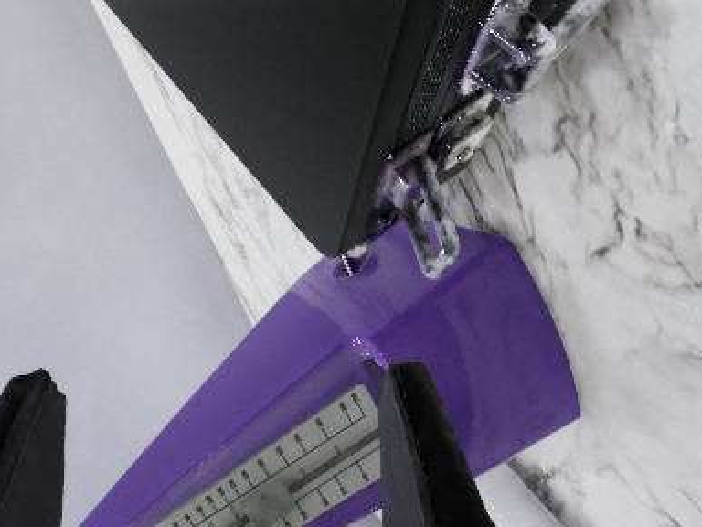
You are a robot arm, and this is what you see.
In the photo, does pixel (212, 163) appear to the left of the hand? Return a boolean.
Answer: true
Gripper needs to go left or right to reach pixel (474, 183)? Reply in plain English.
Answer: In the photo, pixel (474, 183) is found to the right of the gripper.
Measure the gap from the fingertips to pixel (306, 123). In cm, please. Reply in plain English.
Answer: The straight-line distance between the gripper tips and pixel (306, 123) is 10.8 cm.
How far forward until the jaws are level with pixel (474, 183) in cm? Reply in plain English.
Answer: In the gripper's forward direction, the gap from the tips to pixel (474, 183) measures 15.2 cm.
